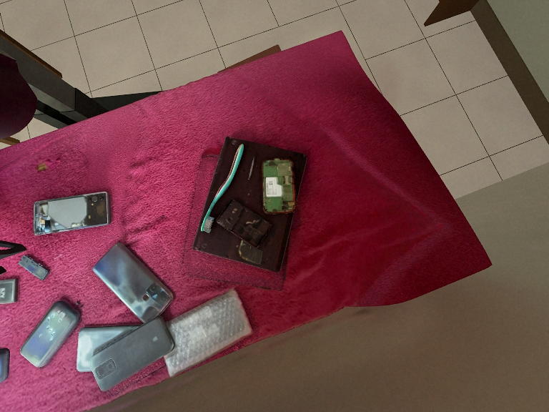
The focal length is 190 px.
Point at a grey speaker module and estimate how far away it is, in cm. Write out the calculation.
Position in the image: (39, 270)
Edge pixels: (21, 258), (47, 276)
Apparent size = sqrt((47 - 21)^2 + (276 - 258)^2) = 32 px
True size ≈ 6.7 cm
Distance = focal length * true size / apparent size = 190 * 6.7 / 32 = 39.8 cm
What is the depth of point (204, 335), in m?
0.358
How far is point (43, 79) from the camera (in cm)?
50.7
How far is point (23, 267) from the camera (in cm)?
38.3
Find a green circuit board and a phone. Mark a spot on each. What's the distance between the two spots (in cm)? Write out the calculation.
Green circuit board: pixel (272, 199), depth ≈ 36.2 cm
Phone: pixel (111, 357), depth ≈ 35.0 cm
Offset across the image ≈ 42.7 cm
Depth offset = 36.2 - 35.0 = 1.2 cm
Distance = sqrt(offset across the image^2 + depth offset^2) = sqrt(42.7^2 + 1.2^2) = 42.7 cm
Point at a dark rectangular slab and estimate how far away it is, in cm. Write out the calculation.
Position in the image: (217, 246)
Edge pixels: (235, 260), (265, 144)
Apparent size = sqrt((265 - 235)^2 + (260 - 144)^2) = 120 px
True size ≈ 24.1 cm
Distance = focal length * true size / apparent size = 190 * 24.1 / 120 = 38.2 cm
